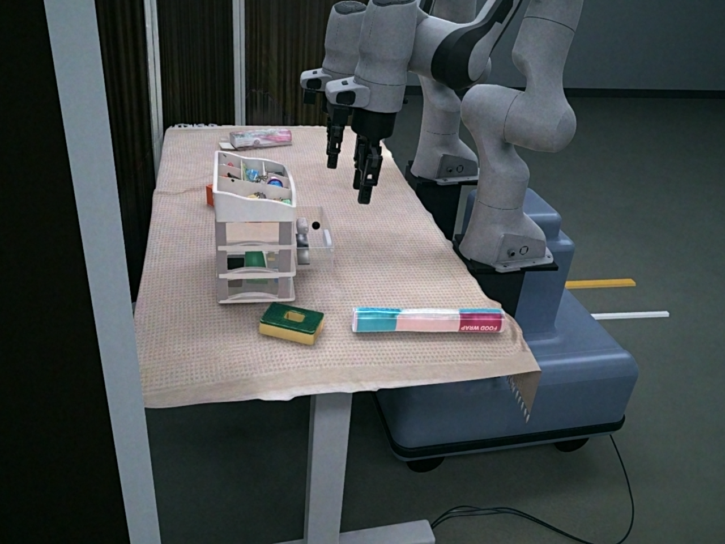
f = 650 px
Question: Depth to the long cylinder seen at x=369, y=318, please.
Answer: 1.22 m

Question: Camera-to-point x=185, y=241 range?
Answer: 1.50 m

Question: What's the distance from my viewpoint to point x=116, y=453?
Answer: 0.73 m

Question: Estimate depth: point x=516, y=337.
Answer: 1.27 m

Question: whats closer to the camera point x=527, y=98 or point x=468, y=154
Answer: point x=527, y=98

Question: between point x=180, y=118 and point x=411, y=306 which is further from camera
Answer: point x=180, y=118

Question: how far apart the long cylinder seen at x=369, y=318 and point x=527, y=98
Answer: 0.56 m

